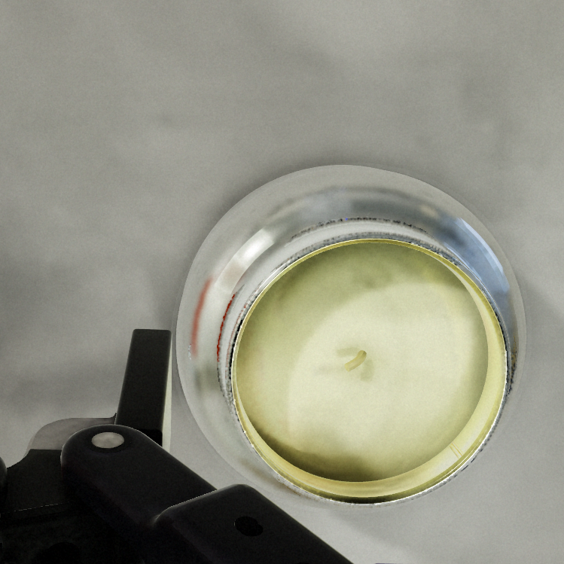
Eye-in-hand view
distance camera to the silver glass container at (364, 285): 19.5 centimeters
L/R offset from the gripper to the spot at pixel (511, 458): 5.0 centimeters to the right
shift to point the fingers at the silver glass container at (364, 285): 0.0 centimeters to the left / 0.5 centimeters up
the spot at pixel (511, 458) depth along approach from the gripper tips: 6.3 centimeters
